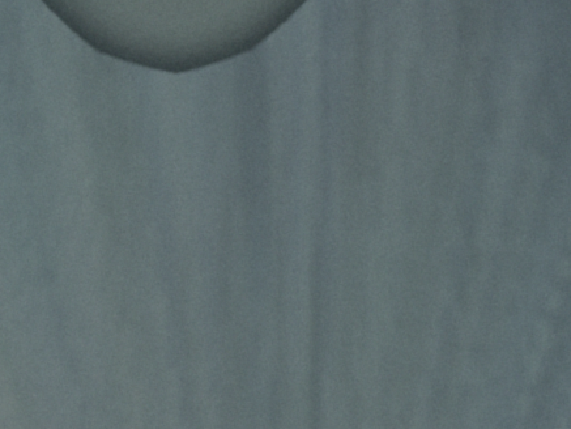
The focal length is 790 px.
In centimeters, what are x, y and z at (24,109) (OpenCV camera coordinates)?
(-0.6, -0.2, 1.8)

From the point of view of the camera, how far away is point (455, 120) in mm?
19

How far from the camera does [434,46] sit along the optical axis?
18mm

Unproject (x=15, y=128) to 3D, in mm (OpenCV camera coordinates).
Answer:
(-6, -2, 19)

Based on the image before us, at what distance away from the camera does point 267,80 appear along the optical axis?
0.060 ft

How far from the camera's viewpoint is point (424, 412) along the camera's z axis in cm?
2.5

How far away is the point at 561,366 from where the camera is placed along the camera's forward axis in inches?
1.01

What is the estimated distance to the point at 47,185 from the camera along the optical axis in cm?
2.0

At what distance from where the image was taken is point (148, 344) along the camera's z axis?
2.2 centimetres

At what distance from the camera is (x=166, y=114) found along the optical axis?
0.018 metres

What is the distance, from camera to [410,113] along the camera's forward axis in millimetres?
19

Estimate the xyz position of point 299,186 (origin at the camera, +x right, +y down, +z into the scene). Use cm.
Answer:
(0.0, -0.1, 2.0)
